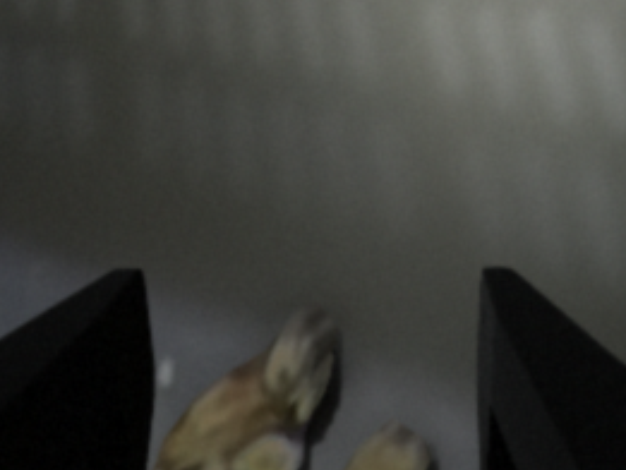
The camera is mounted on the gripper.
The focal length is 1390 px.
- Say the depth of the slice at [298, 348].
- 27.9 centimetres.
- which is deeper the surface at [61, 195] or the surface at [519, 164]
- The surface at [61, 195].
- Estimate the camera's range to the surface at [368, 440].
- 27.3 centimetres.
- Depth estimate for the surface at [358, 252], please.
- 28.8 centimetres.
- Depth reading at the surface at [135, 80]?
- 32.6 centimetres.
